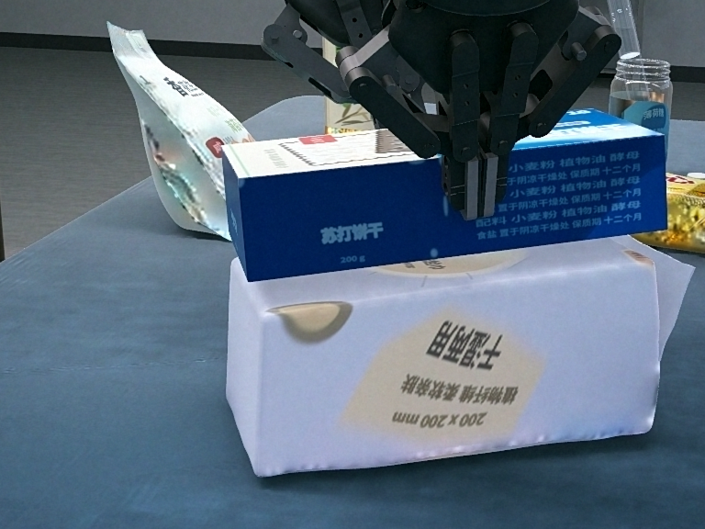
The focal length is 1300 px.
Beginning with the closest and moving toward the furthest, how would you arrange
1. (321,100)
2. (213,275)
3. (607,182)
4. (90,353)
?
(607,182), (90,353), (213,275), (321,100)

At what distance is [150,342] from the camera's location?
0.816 meters

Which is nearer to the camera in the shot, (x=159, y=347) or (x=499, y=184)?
(x=499, y=184)

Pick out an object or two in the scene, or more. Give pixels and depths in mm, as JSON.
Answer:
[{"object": "white snack bag", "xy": [195, 156], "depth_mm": 1022}]

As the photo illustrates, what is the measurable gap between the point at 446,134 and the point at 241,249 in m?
0.118

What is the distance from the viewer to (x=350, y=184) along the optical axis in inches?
24.16

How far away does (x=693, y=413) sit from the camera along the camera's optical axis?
0.720 meters

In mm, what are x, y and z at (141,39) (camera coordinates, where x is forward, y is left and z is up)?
(1105, 178, 190)

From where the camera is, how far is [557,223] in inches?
25.28

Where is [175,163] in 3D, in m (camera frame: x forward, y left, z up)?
(1.030, 0.140, 0.079)

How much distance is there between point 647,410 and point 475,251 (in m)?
0.128

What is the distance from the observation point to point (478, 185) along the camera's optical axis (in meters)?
0.600

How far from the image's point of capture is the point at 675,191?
1014mm

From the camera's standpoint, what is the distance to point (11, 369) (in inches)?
30.29

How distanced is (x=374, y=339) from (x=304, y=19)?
7.98 inches

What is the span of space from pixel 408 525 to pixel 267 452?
3.11 inches

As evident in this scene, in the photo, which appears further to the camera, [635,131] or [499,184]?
[635,131]

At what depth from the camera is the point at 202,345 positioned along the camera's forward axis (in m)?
0.811
